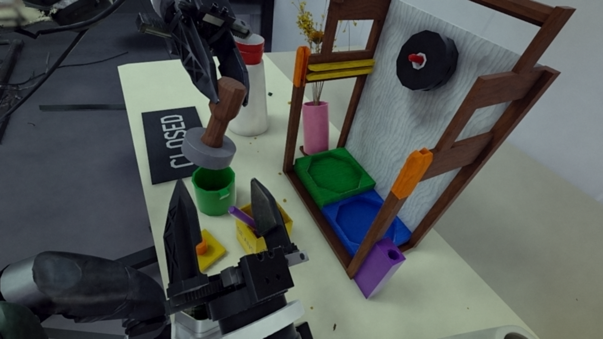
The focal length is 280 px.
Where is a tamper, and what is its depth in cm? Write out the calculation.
Pixel: (203, 145)
Edge pixels: (200, 166), (237, 80)
Span in pixels = sqrt((237 - 200)^2 + (166 - 80)^2) = 94 px
Actual span: about 8.2 cm
Distance = focal length * actual span / span in pixels = 280 * 8.2 / 94 = 24.4 cm
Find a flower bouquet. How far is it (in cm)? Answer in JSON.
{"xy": [316, 39], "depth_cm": 51.0}
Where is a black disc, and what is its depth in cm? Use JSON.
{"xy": [406, 73], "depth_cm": 31.4}
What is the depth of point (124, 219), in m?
1.237
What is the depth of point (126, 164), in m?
1.468
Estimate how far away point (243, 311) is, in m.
0.178
